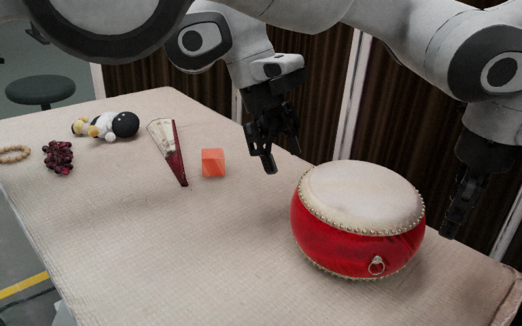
* **the drum_width:** 0.223 metres
* **proximity winner the orange red block vs the stool:** the orange red block
* **width of the orange red block:** 0.052 metres
